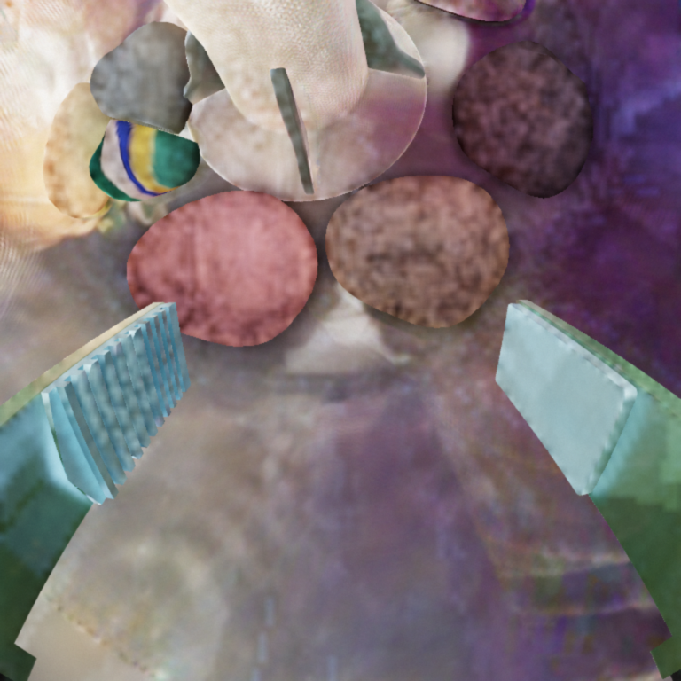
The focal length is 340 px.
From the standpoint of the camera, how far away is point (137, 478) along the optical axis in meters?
0.179

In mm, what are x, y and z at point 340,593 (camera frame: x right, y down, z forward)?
(0, 122, 135)

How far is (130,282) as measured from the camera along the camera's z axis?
25.0 centimetres

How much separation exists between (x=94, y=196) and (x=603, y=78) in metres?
0.453

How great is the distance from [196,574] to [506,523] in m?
0.160

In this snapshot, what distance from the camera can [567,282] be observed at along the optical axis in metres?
0.243

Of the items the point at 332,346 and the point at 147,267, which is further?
the point at 332,346

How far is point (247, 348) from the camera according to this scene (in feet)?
0.999

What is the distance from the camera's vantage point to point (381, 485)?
7.91 inches

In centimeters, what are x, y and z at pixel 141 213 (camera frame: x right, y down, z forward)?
(-17.7, -11.3, 25.7)

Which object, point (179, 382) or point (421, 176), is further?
point (421, 176)

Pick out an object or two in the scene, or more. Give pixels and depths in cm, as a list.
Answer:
- dark purplish-brown disc [522,94]: 16.4 cm
- reddish-pink cloth [248,277]: 24.6 cm

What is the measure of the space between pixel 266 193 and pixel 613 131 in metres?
0.302

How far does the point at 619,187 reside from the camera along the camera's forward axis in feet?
0.650

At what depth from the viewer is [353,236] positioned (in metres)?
0.235

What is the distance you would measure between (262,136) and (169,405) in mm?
207

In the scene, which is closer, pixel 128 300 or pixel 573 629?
pixel 573 629

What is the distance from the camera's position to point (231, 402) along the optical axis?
0.940 feet
